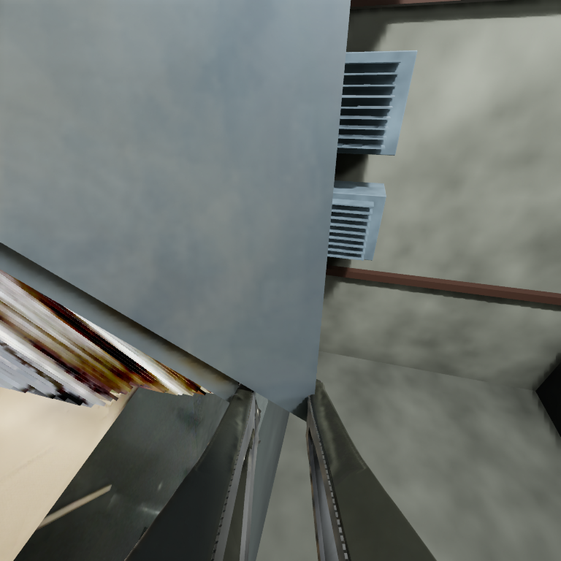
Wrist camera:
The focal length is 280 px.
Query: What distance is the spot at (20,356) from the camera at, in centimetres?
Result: about 6.8 centimeters
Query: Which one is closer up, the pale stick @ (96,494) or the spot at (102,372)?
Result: the spot at (102,372)
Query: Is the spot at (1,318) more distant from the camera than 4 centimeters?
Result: yep
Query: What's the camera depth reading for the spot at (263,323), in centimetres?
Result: about 7.0 centimeters
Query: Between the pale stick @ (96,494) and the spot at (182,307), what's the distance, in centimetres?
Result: about 111.8 centimeters
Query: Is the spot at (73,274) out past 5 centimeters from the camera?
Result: yep
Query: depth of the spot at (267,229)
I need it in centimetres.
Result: about 5.4 centimeters
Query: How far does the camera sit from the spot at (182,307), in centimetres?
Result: about 6.8 centimeters
